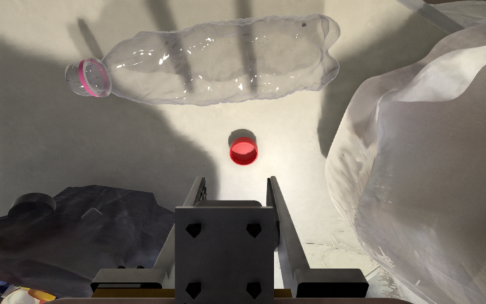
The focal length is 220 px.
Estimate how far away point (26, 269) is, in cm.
14.6
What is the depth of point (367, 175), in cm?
17.5
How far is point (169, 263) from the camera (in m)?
0.098
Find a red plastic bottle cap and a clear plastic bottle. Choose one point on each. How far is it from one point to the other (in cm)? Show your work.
Red plastic bottle cap: pixel (243, 149), depth ≈ 24.3 cm
Clear plastic bottle: pixel (162, 69), depth ≈ 15.2 cm
Gap across the image ≈ 7.8 cm
Depth gap = 24.3 - 15.2 = 9.1 cm
Total distance = √(gap across the image² + depth gap²) = √(7.8² + 9.1²) = 12.0 cm
